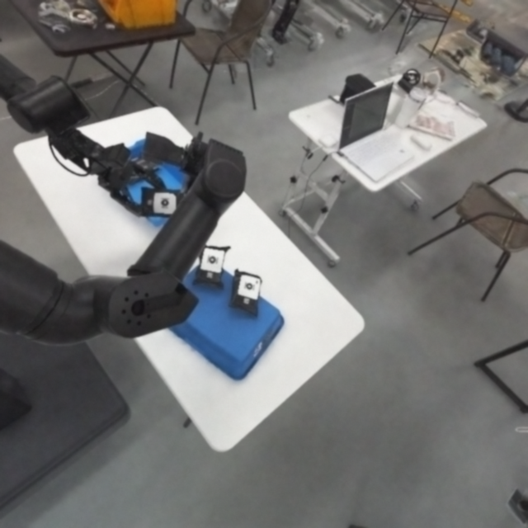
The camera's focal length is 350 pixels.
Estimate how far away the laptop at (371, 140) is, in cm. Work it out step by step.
True size ≈ 37.5 cm
Edges: (359, 94), (382, 177)
Apparent size = √((382 - 359)² + (177 - 94)²) = 86 px
Depth = focal length · true size / apparent size = 350 · 37.5 / 86 = 152.6 cm
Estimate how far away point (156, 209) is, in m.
0.932
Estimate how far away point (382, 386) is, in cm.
182.1
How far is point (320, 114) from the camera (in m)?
1.769
